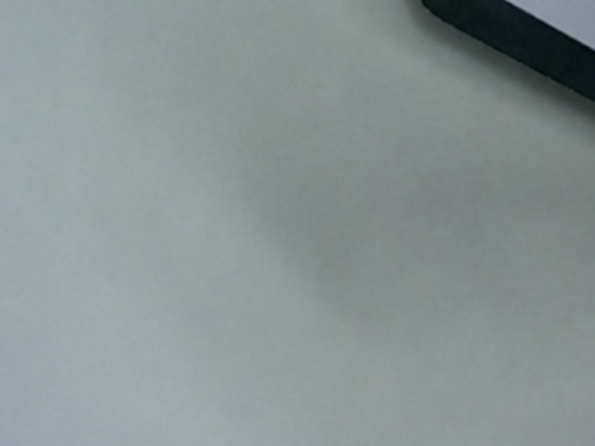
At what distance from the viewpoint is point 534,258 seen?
0.753 ft

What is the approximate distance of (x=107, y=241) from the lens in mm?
236

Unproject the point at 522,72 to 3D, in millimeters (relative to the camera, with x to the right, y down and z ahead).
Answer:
(46, -31, 224)

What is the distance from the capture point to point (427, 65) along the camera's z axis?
0.226 metres

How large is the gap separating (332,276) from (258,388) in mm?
29

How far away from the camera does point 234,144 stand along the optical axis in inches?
9.09

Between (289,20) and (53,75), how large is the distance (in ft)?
0.164

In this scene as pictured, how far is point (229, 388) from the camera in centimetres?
23.8

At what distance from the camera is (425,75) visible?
226 mm

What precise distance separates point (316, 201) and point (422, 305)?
1.23 inches

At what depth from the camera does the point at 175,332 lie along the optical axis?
9.34 inches

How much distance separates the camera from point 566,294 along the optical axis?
230 mm

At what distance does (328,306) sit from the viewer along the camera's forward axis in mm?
234

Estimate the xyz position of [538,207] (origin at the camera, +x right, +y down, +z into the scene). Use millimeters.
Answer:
(50, -3, 228)

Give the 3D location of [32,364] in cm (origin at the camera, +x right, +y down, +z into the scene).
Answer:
(-5.6, 3.0, 24.1)

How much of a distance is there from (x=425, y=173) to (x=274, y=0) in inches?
1.86
